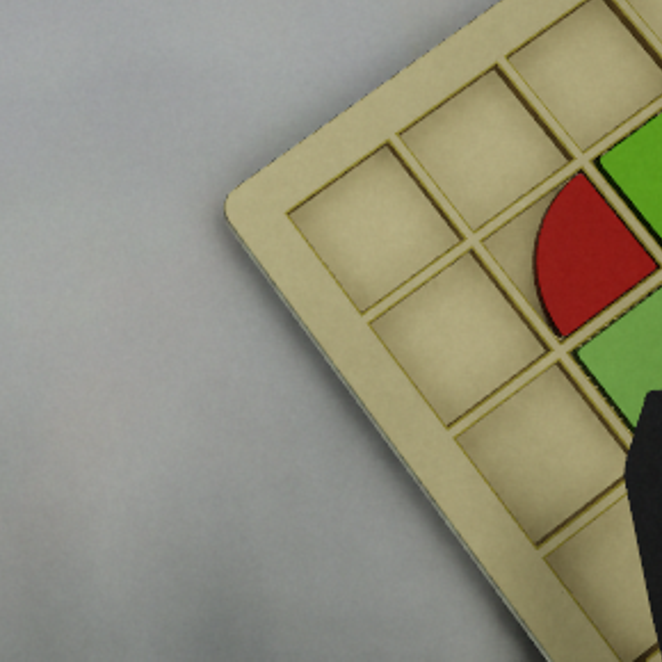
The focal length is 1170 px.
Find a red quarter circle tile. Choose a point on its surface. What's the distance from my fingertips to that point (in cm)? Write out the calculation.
Where the fingertips would meet: pixel (244, 437), depth ≈ 13.4 cm
Red quarter circle tile: pixel (606, 252), depth ≈ 24.1 cm
Ahead = object depth - fingertip depth = 24.1 - 13.4 = 10.7 cm
Right of the fingertips ≈ 7.8 cm
Down from the fingertips ≈ -1.7 cm
Straight-line distance = sqrt(ahead^2 + right^2 + down^2) = sqrt(10.7^2 + 7.8^2 + (-1.7)^2) = 13.3 cm
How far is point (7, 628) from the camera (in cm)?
23.6
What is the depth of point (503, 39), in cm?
25.2
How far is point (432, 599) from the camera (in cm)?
23.6
